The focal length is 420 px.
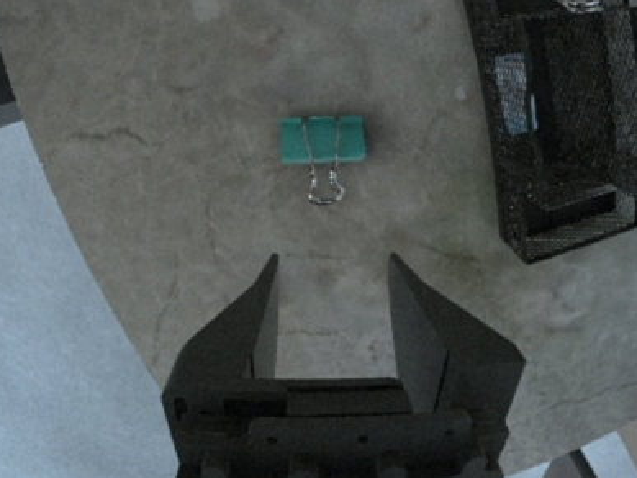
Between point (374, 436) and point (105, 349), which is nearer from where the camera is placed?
point (374, 436)

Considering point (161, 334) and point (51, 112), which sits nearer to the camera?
point (51, 112)

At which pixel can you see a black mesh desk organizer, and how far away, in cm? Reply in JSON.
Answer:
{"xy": [557, 161], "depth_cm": 25.4}

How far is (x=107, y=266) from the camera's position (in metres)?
0.286

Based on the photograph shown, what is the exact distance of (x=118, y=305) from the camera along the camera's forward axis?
0.987 feet

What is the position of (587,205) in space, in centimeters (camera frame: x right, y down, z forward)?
(20.6, -2.3, 27.5)

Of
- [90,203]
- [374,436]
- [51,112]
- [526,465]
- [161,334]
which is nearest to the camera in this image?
[374,436]

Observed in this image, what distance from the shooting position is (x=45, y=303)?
3.835ft

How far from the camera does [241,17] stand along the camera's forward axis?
220mm

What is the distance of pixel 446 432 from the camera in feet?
0.286

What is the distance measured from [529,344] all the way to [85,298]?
1.236 metres

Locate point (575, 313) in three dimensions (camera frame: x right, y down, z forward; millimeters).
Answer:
(229, 68, 322)

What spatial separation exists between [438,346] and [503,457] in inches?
16.08

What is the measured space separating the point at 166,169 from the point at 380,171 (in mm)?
139

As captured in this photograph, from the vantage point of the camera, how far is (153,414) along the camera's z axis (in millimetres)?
1383

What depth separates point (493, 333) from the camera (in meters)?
0.115

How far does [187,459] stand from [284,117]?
20.4 cm

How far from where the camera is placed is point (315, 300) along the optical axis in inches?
11.91
